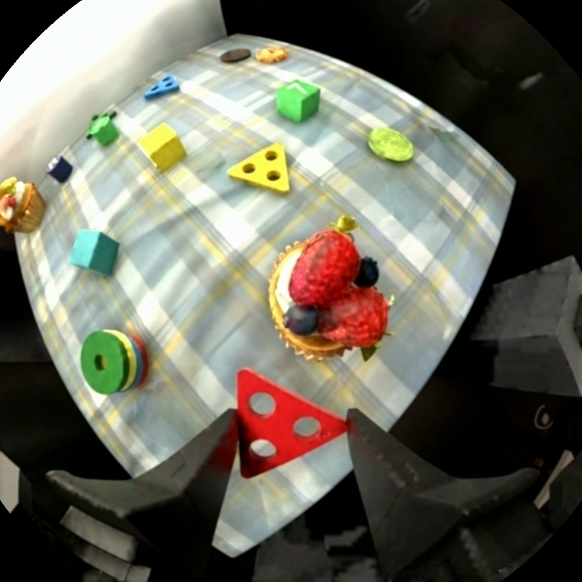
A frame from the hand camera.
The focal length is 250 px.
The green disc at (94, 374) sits 12.3 cm from the camera.
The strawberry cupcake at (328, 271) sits 9.2 cm from the camera.
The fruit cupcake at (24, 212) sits 15.1 cm from the camera.
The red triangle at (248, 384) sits 9.7 cm from the camera.
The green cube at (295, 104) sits 17.8 cm from the camera.
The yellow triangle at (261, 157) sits 18.1 cm from the camera.
